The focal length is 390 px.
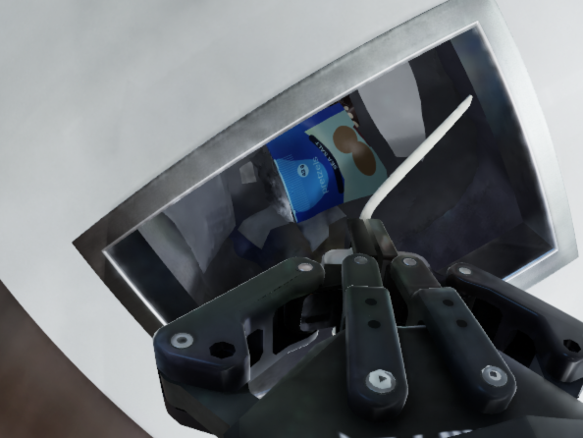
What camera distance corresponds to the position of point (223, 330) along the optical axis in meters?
0.088

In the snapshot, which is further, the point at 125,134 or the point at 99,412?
the point at 99,412

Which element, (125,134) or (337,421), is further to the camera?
(125,134)

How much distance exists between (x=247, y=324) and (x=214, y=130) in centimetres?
12.9

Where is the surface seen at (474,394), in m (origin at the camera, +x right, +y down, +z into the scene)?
(0.038, 0.035, 0.067)

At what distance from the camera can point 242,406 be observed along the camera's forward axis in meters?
0.077

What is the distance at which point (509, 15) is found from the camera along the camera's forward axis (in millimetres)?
168

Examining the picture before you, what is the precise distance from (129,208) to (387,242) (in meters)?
0.151

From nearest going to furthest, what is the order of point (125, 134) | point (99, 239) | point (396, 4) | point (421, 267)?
point (421, 267) → point (396, 4) → point (125, 134) → point (99, 239)

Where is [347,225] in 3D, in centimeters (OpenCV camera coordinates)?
(2.3, 0.3, 15.9)

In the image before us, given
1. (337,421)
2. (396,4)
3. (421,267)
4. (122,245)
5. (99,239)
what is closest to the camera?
(337,421)

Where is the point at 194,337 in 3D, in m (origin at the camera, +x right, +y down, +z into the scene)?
(-0.022, 0.027, 0.085)

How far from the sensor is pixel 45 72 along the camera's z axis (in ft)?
0.603

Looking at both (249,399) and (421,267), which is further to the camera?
(421,267)

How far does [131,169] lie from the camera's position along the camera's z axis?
20.6 centimetres

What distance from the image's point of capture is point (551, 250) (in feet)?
0.719

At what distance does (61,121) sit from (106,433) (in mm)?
244

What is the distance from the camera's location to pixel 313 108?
191 mm

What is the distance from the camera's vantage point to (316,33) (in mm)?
178

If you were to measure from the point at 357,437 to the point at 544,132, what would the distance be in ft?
0.679

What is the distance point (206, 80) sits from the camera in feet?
0.616

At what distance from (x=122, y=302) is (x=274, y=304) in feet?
0.585

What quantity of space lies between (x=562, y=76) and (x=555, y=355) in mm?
177
